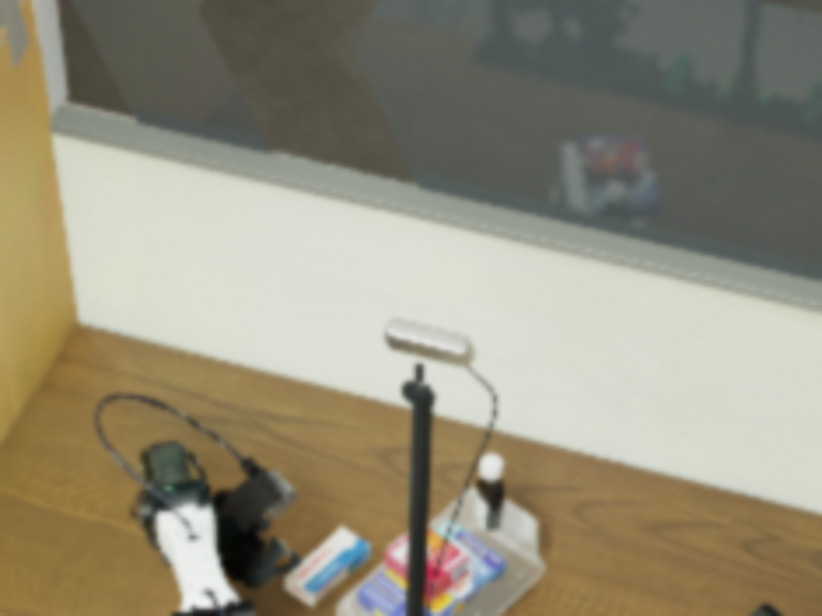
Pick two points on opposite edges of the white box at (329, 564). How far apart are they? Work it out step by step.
Physical size ≈ 12.2 cm
Edge pixels: (293, 594), (360, 539)
Size in pixels = √((360 − 293)² + (594 − 539)²) = 87 px
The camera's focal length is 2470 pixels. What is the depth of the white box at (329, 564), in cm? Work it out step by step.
Distance from the camera = focal length × physical size / size in pixels = 2470 × 12.2 / 87 = 346.4 cm
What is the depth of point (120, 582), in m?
3.322
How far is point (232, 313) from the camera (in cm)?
355.2
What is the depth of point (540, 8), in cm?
304.9
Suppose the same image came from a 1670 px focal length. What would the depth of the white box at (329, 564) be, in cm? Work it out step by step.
Distance from the camera = focal length × physical size / size in pixels = 1670 × 12.2 / 87 = 234.2 cm
